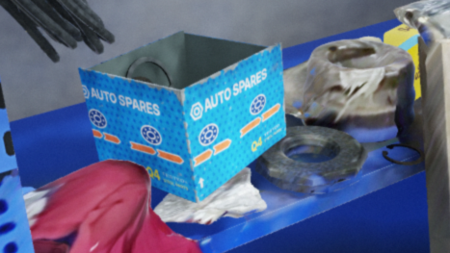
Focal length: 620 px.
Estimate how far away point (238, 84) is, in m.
0.570
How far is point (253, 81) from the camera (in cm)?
58.7
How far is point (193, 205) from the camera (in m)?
0.599
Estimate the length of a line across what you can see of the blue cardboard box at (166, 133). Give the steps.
Physical span ≈ 19.7 cm
Edges: (97, 149), (285, 107)
Span in the image = √((285 − 97)² + (149 − 107)²) = 193 px
